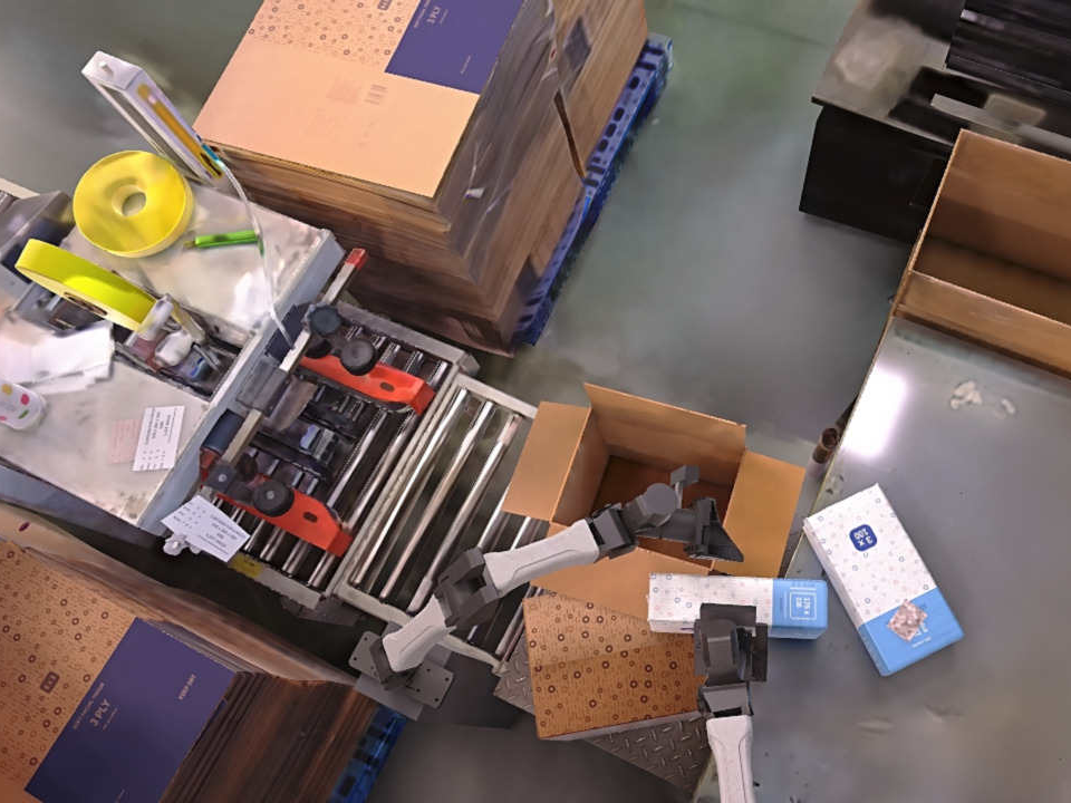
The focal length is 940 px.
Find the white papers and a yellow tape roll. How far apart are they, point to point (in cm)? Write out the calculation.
White papers: at (64, 352), depth ≈ 189.4 cm
Yellow tape roll: at (164, 201), depth ≈ 194.9 cm
Gap across the image ≈ 36.1 cm
Depth gap = 194.9 - 189.4 = 5.5 cm
Total distance = sqrt(gap across the image^2 + depth gap^2) = sqrt(36.1^2 + 5.5^2) = 36.5 cm
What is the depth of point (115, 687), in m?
1.731
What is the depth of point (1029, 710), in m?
1.684
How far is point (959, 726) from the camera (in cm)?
168.3
